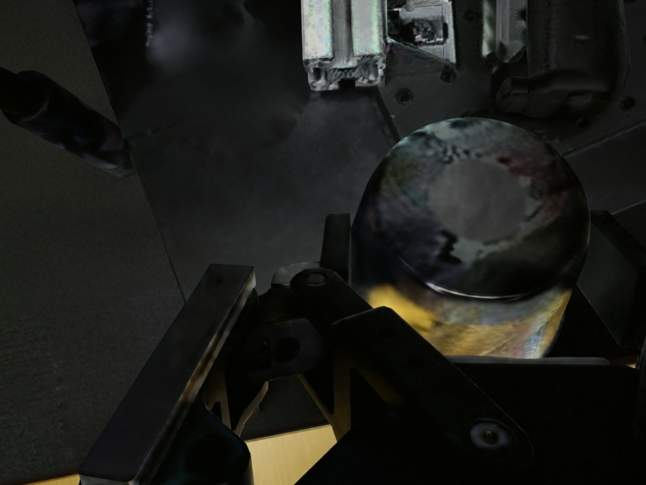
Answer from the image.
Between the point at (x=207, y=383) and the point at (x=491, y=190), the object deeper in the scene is the point at (x=491, y=190).
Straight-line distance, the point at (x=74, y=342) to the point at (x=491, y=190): 118.8cm.
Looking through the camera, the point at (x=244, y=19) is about 31.8cm away.
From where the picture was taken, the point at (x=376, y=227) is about 14.3cm away.
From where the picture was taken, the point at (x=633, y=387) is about 9.3cm away.
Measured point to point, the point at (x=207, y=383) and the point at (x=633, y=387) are 7.3cm apart.
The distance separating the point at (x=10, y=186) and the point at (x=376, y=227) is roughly 129.4cm.
